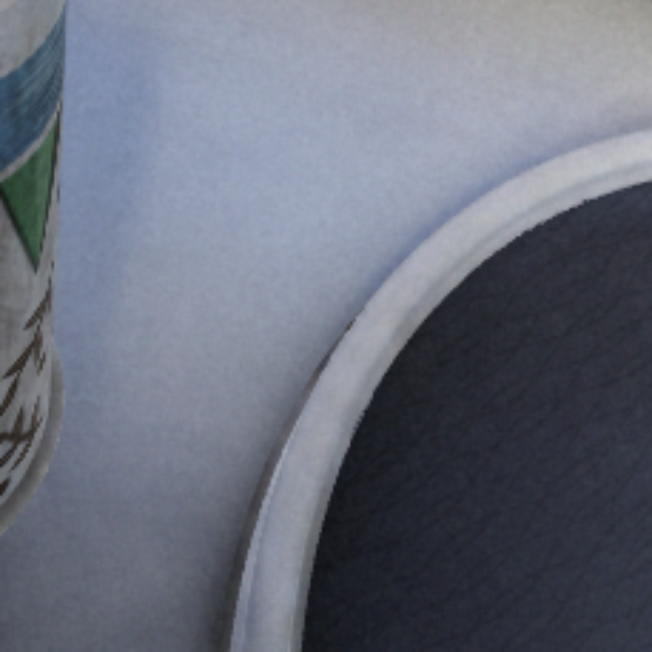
From the camera, how far is the point at 636,314? Tell me briefly.
Roughly 43.2 centimeters.

Could you estimate how far the point at 314,511 is from the camera? Tell me briefly.
Somewhere near 36.2 centimeters.

Which is closer: the point at 380,163, the point at 280,437? Tell me briefly.
The nearer one is the point at 280,437.

Give me the depth of the point at 599,27. Tell me briefly.
It's roughly 53.5 centimeters from the lens.

Tell me the distance between the camera and the point at 55,533. Tell me briefly.
The depth is 36.9 centimeters.

